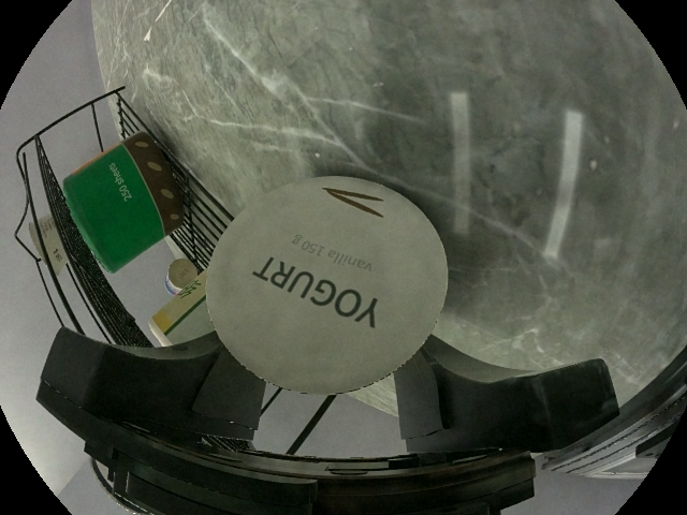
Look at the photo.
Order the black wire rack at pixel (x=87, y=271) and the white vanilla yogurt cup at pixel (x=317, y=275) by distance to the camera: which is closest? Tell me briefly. The white vanilla yogurt cup, I think.
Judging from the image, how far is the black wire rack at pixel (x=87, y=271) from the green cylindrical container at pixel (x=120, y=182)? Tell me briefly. Roughly 83 millimetres.
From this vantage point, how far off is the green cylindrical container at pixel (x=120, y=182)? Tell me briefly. Looks like 162 millimetres.
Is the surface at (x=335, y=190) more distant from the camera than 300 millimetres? No.
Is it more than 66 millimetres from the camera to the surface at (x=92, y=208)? Yes.
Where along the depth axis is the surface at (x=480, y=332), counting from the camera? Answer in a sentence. That's 137 millimetres.
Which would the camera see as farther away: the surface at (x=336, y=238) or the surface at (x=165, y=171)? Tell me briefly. Probably the surface at (x=165, y=171).
